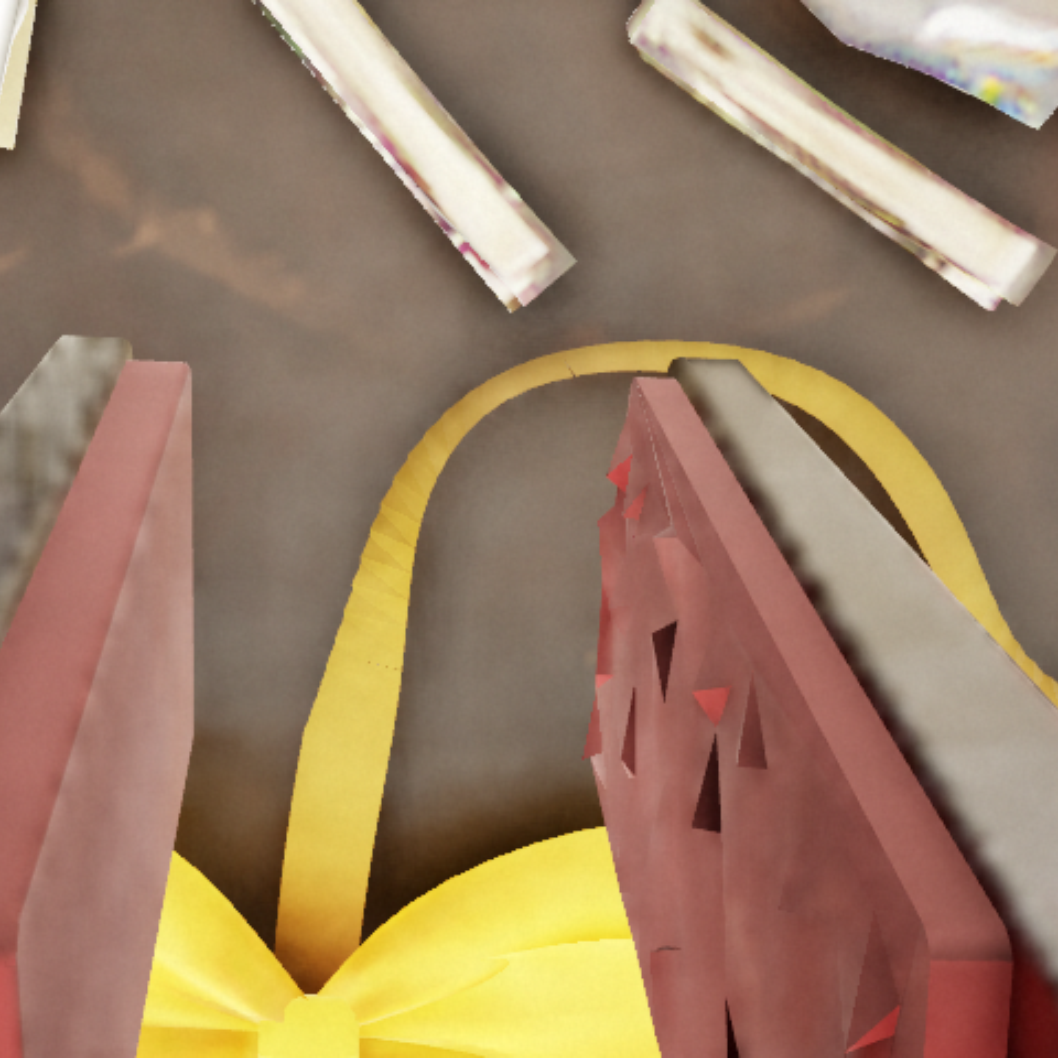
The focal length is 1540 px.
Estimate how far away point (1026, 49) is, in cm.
13.6
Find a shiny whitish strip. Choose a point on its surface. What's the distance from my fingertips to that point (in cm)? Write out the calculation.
Where the fingertips would meet: pixel (391, 562), depth ≈ 7.9 cm
Shiny whitish strip: pixel (702, 42), depth ≈ 14.7 cm
Forward = object depth − fingertip depth = 14.7 − 7.9 = 6.8 cm
Right of the fingertips ≈ 3.1 cm
Down from the fingertips ≈ -4.8 cm
Distance = √(forward² + right² + down²) = √(6.8² + 3.1² + (-4.8)²) = 8.9 cm
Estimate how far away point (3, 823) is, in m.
0.04
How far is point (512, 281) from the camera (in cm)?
14.4
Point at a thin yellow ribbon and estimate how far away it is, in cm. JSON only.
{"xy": [353, 801], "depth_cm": 15.2}
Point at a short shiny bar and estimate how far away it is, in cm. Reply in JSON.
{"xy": [1, 36], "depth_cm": 14.1}
